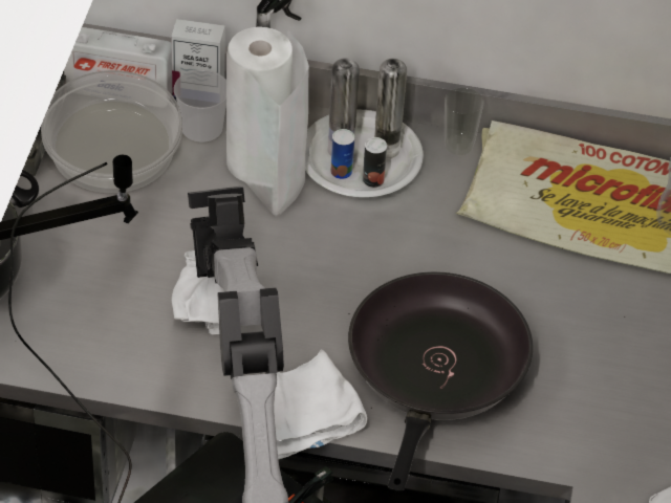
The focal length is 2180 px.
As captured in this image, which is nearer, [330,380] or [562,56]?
[330,380]

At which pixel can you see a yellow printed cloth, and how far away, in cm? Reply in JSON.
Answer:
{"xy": [588, 198], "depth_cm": 400.7}

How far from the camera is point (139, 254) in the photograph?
12.718ft

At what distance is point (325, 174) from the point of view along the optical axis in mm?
4028

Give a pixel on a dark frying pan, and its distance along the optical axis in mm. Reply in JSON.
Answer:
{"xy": [433, 322], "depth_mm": 3788}

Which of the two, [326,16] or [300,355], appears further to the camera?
[326,16]

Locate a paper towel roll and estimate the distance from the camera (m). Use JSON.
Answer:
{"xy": [267, 93], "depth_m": 3.849}

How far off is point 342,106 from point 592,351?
2.108ft

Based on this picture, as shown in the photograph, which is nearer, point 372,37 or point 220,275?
point 220,275

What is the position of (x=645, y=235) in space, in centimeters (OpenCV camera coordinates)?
(56.1, -2.9, 395.0)

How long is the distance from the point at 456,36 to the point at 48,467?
42.27 inches

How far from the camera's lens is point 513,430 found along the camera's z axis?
3643 mm

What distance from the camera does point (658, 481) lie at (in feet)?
11.756

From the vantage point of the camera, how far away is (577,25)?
390.9 cm

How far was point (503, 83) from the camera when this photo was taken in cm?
404.3

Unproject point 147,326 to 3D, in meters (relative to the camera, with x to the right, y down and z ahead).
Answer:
(-0.325, 0.129, 3.763)

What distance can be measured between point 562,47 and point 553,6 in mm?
96

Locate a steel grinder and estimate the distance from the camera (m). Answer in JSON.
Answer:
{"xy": [346, 106], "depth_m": 3.955}

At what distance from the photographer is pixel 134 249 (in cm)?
388.3

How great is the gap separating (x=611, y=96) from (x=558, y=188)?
194mm

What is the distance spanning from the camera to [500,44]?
13.046 ft
